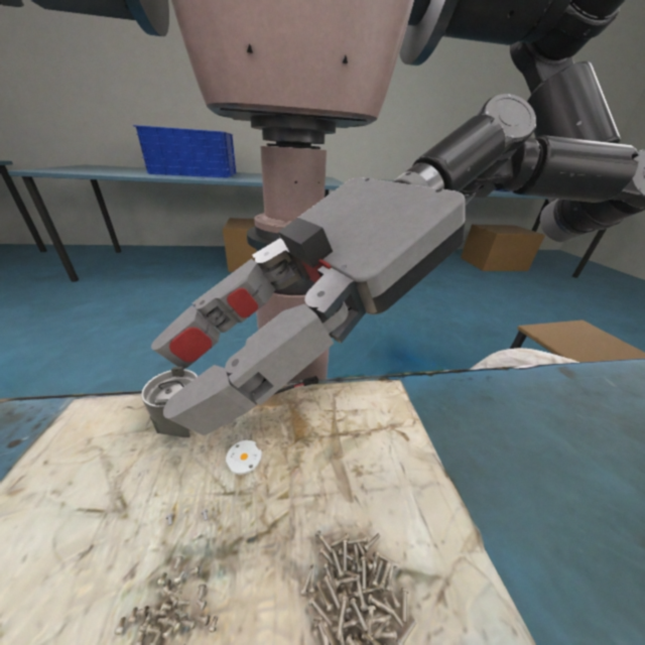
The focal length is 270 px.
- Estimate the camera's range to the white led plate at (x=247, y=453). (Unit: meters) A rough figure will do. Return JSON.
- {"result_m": 0.23}
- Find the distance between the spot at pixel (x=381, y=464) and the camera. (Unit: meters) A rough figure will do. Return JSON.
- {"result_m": 0.23}
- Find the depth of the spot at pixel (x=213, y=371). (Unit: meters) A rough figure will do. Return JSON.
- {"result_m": 0.19}
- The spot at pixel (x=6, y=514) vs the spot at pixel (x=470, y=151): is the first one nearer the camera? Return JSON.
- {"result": true}
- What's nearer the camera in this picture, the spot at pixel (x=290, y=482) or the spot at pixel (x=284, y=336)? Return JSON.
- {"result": "spot at pixel (x=284, y=336)"}
